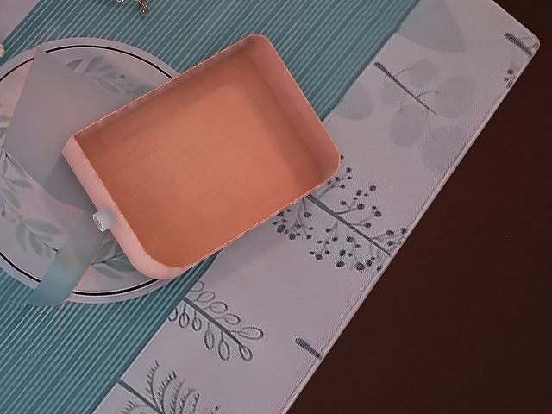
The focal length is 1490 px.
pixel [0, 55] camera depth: 1182 millimeters.
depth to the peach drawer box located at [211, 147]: 1218 millimeters.
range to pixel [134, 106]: 1177 millimeters.
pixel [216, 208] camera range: 1208 millimeters.
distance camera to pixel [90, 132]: 1171 millimeters.
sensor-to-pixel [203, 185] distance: 1209 millimeters.
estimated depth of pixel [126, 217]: 1185 millimeters.
